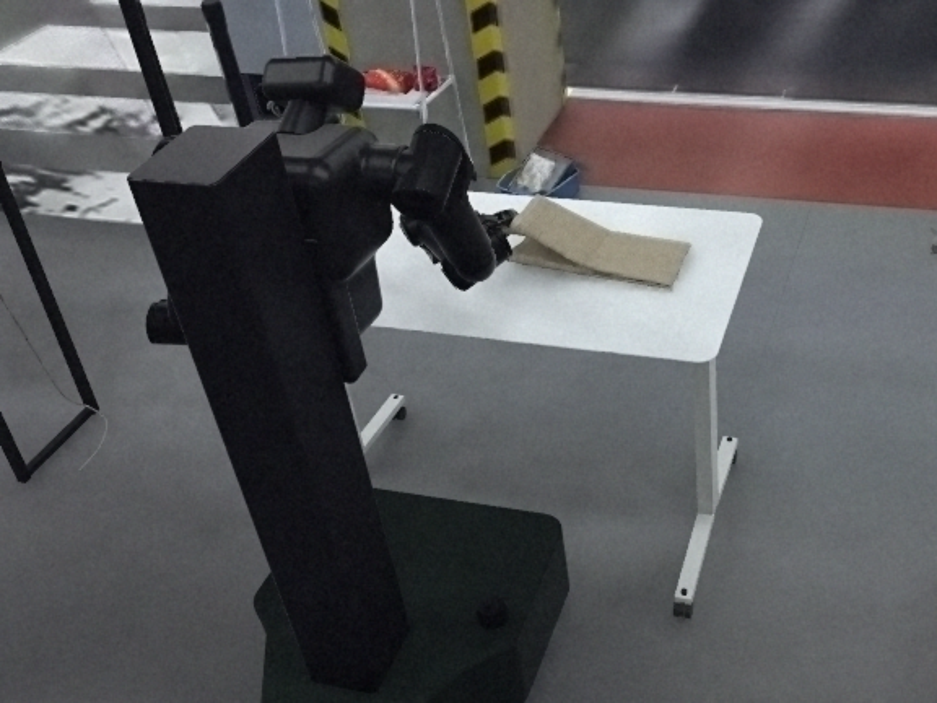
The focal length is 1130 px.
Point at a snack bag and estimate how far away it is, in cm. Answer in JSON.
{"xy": [381, 78], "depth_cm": 428.0}
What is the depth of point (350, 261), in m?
1.845
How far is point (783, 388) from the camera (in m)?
3.439
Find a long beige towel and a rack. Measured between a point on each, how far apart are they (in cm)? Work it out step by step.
Long beige towel: at (570, 233), depth ~ 258.8 cm
Rack: at (378, 98), depth ~ 425.7 cm
Gap in the image plane ~ 105.2 cm
Depth gap = 425.7 - 258.8 = 166.9 cm
Distance = sqrt(gap in the image plane**2 + depth gap**2) = sqrt(105.2**2 + 166.9**2) = 197.3 cm
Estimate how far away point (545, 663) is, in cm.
265.6
